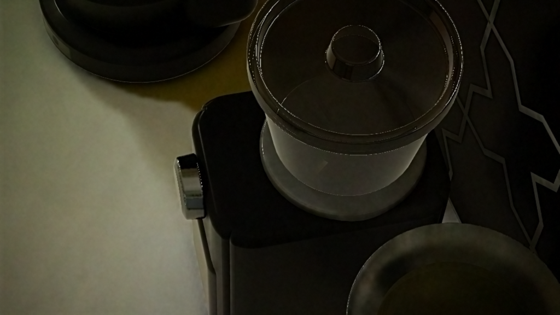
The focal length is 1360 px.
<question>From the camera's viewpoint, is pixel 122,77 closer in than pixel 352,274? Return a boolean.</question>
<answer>False</answer>
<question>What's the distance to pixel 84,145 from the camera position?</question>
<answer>The camera is 1046 millimetres from pixel 84,145.</answer>
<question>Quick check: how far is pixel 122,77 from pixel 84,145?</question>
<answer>I'd say 64 millimetres.</answer>
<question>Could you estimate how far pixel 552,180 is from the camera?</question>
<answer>Somewhere near 825 millimetres.</answer>
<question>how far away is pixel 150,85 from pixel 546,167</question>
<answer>Just about 368 millimetres.</answer>
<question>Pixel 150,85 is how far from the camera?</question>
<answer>About 1077 millimetres.</answer>
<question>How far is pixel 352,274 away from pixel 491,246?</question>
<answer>approx 109 millimetres</answer>
